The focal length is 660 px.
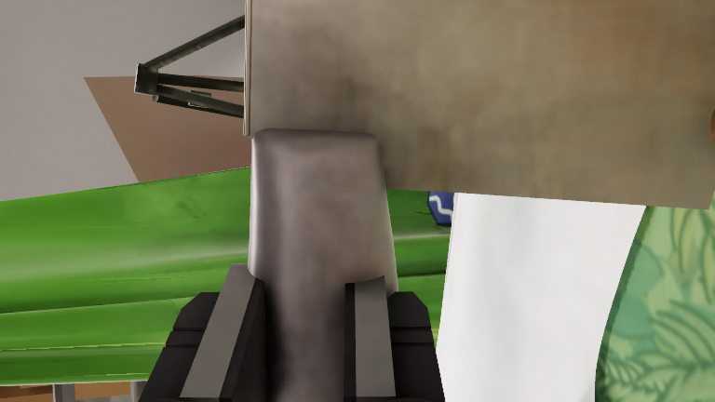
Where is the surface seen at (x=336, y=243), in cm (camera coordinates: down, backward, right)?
(0.7, -10.6, -0.3)

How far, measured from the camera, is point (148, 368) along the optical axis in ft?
4.348

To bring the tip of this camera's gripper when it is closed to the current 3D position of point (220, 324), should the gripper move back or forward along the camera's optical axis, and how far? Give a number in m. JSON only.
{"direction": "back", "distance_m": 0.017}

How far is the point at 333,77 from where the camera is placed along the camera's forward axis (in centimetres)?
10.6

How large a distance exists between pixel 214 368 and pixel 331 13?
0.056 metres

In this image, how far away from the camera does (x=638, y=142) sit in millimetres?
113

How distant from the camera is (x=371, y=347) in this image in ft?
0.302

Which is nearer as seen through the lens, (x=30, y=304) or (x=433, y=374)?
(x=433, y=374)

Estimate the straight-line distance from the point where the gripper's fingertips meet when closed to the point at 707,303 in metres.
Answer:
0.164

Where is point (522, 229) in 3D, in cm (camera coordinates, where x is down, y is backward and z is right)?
(1.3, -29.8, 7.5)

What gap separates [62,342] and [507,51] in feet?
4.280

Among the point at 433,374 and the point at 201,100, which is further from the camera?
the point at 201,100

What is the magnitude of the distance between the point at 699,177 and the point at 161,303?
52.86 inches

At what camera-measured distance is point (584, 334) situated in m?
0.274

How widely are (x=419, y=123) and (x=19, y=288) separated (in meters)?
1.387

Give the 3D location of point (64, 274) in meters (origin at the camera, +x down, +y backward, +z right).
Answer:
(0.153, -1.372, -0.613)

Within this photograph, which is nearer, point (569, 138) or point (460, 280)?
point (569, 138)

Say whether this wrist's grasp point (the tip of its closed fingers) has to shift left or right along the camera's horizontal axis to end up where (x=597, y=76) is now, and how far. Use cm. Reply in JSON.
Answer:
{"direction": "right", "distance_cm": 4.9}

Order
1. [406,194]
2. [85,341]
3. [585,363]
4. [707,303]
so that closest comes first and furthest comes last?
1. [707,303]
2. [585,363]
3. [85,341]
4. [406,194]

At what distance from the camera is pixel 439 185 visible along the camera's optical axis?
112 millimetres

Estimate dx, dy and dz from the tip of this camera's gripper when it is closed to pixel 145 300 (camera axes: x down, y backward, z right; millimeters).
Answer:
(184, -1254, -433)

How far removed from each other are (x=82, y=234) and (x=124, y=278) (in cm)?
39.2

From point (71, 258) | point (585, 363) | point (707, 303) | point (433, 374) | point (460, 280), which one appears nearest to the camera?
point (433, 374)

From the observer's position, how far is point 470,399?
12.99 inches

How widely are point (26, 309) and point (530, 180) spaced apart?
1.383m

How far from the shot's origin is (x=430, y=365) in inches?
3.73

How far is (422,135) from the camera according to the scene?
0.110 m
